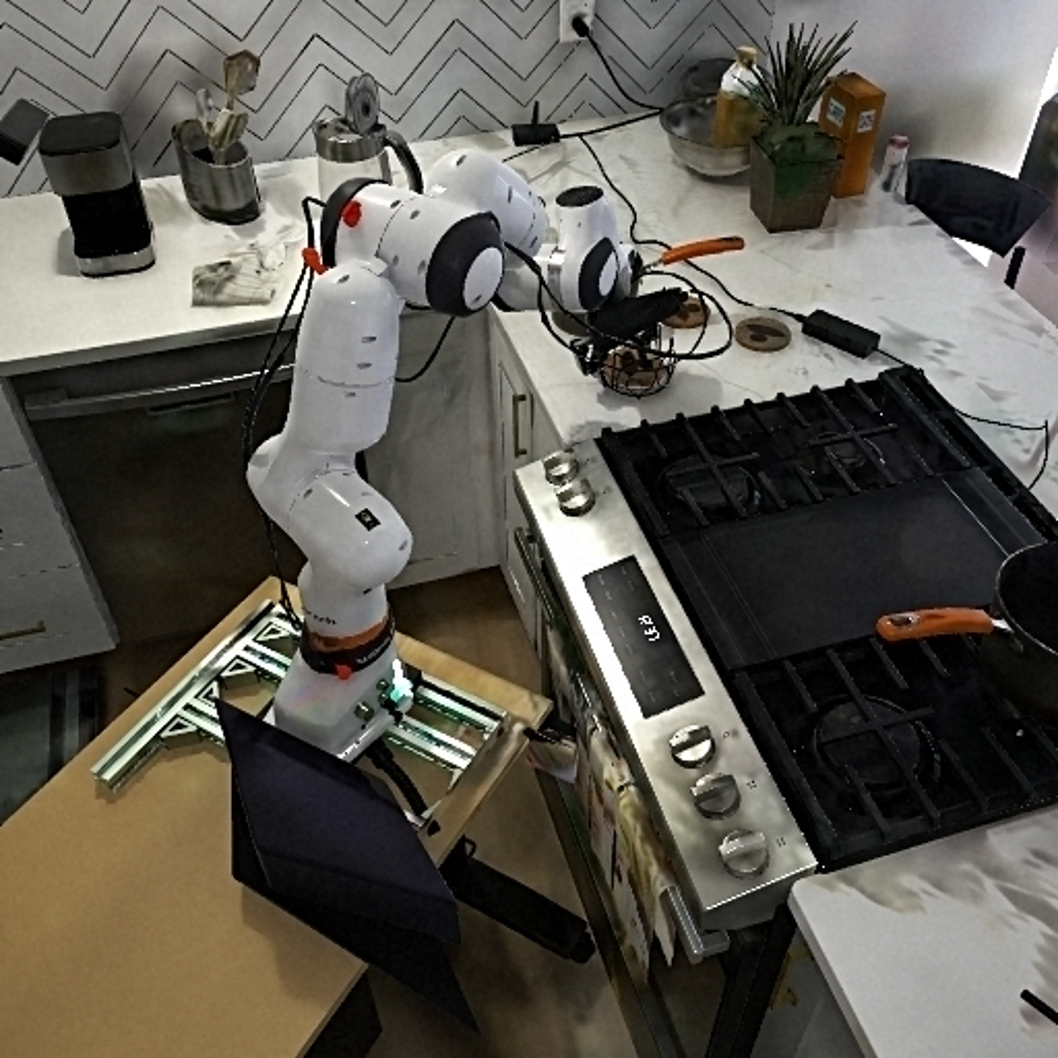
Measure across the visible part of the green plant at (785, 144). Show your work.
Actual size ≈ 35.7 cm
Endpoints: (777, 233), (795, 37)
Size in the image = √((795 - 777)² + (233 - 37)²) = 197 px
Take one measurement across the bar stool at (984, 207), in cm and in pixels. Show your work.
Actual size ≈ 27.1 cm
Endpoints: (907, 177), (1030, 226)
Size in the image = √((1030 - 907)² + (226 - 177)²) = 132 px
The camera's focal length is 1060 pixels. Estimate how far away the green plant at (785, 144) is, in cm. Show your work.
Depth = focal length × actual size / size in the image = 1060 × 35.7 / 197 = 192.1 cm
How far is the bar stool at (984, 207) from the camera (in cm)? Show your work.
Depth = focal length × actual size / size in the image = 1060 × 27.1 / 132 = 217.6 cm
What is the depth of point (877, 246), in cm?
209.2
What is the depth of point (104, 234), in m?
2.07
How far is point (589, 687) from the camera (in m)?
1.50
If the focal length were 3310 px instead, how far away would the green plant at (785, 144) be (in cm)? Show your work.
Depth = focal length × actual size / size in the image = 3310 × 35.7 / 197 = 599.8 cm
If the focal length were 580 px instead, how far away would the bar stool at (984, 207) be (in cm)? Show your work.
Depth = focal length × actual size / size in the image = 580 × 27.1 / 132 = 119.1 cm
